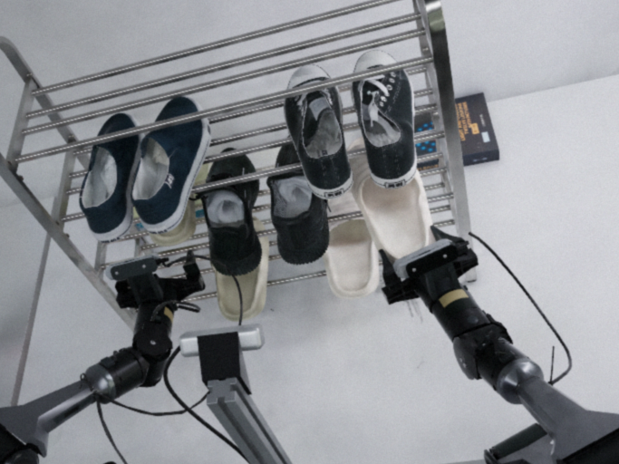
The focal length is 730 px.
Where along the depth axis is the navy blue slip-on shoe @ (156, 186), counting from the camera? Give it in feet.
about 3.8 ft
From this vantage point, how far off is the point at (373, 344)? Give it in feet.
about 4.4 ft
Distance of the point at (538, 151) from the lens? Give it in feet.
about 5.0 ft
How far from the navy blue slip-on shoe @ (156, 186) is the black canvas shoe @ (333, 178)? Give it in feet.
about 1.0 ft
Based on this photo, what's the distance between the silver metal shoe rack @ (433, 60) and the point at (343, 165)? Give it in feet.
about 0.6 ft
